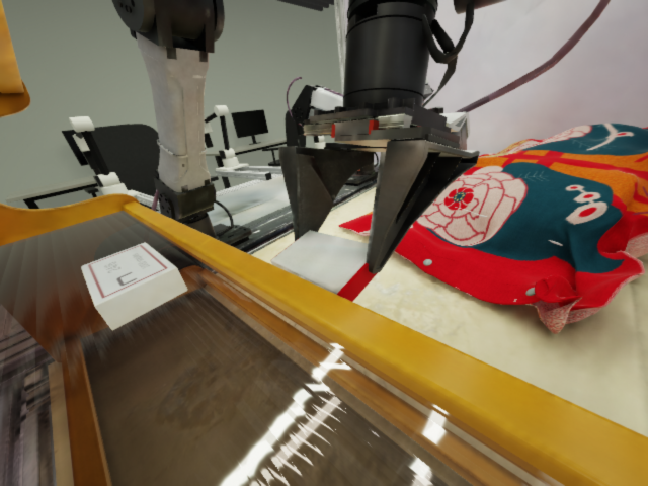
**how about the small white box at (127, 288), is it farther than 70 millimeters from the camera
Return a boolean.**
True

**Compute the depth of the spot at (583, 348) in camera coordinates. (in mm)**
234

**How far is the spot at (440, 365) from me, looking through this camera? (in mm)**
68

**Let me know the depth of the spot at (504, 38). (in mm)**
723

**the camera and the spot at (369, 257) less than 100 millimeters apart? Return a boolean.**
False

